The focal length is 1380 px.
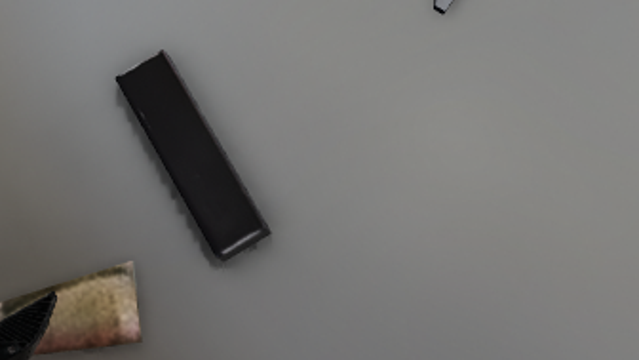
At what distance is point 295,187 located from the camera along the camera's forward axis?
100.8cm

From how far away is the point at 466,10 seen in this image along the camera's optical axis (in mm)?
1016

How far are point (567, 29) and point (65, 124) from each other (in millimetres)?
378

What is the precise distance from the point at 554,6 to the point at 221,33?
9.81 inches

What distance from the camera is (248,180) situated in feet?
3.326

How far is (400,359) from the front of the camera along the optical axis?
97.2 cm

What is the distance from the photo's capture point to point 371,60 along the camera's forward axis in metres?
1.019

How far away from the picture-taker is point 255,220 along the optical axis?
98.4 centimetres

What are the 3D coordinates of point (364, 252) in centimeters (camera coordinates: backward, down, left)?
(-99.1, 5.2, -3.2)

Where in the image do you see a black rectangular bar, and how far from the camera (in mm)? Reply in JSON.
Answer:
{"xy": [181, 143], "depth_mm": 1003}

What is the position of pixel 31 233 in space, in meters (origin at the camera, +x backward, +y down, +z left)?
(-1.029, 0.038, 0.209)

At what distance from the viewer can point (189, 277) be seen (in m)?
1.006

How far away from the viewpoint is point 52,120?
104.4 centimetres
